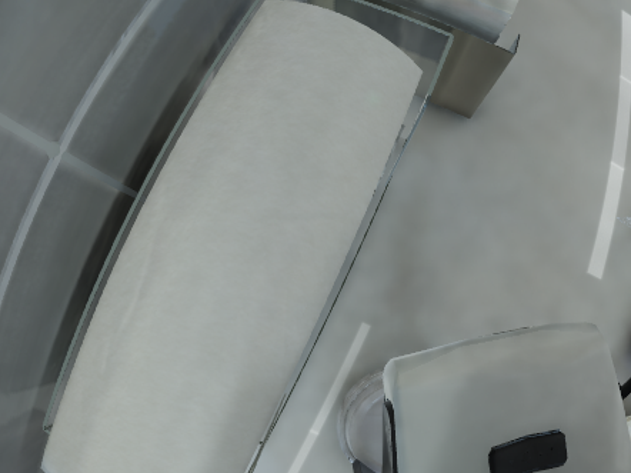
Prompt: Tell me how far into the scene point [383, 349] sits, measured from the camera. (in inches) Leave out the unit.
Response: 12.8

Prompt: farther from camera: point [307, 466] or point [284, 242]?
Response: point [307, 466]

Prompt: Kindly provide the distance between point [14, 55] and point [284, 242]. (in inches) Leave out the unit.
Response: 4.7

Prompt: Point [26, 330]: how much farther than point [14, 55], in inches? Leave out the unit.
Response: 2.4

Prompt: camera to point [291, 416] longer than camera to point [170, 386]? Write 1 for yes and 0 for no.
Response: 1

